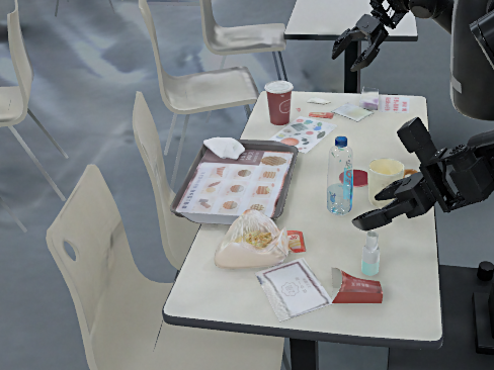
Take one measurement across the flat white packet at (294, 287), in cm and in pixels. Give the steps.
Physical span: about 12.5 cm
Opposite edges: (267, 297), (318, 280)
Span in the image = sqrt((318 - 267)^2 + (297 - 280)^2) = 54 px
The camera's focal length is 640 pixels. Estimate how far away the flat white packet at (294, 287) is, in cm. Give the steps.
Distance = focal length * physical span / span in the image = 640 * 12.5 / 54 = 148.1 cm
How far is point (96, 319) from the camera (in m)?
1.59
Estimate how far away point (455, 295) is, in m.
2.10
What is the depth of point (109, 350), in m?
1.65
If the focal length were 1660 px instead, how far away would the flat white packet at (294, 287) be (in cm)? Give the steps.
Distance = focal length * physical span / span in the image = 1660 * 12.5 / 54 = 384.3 cm
